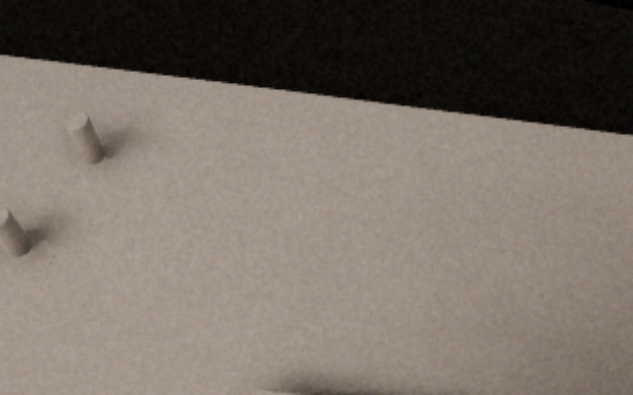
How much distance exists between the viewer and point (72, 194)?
24.6 centimetres

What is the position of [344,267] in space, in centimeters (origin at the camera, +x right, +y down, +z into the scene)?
(0.9, 2.2, 22.5)

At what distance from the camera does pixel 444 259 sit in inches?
8.86

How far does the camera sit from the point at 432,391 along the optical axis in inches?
7.93

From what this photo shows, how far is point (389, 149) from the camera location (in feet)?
0.820

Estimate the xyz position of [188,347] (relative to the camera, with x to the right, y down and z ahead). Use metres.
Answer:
(-0.037, 0.043, 0.213)

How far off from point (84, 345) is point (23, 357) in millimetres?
17

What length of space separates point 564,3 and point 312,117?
4.54 inches

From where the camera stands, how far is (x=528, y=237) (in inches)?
8.97

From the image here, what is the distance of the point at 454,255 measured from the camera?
0.226m

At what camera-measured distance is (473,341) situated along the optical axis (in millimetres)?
209

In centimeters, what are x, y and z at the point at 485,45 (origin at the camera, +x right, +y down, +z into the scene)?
(6.4, -5.7, 28.4)

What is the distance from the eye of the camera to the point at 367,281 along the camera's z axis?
222 millimetres

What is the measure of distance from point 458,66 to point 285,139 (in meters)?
0.074

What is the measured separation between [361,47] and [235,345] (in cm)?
13.0

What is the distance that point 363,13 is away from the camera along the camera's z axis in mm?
297
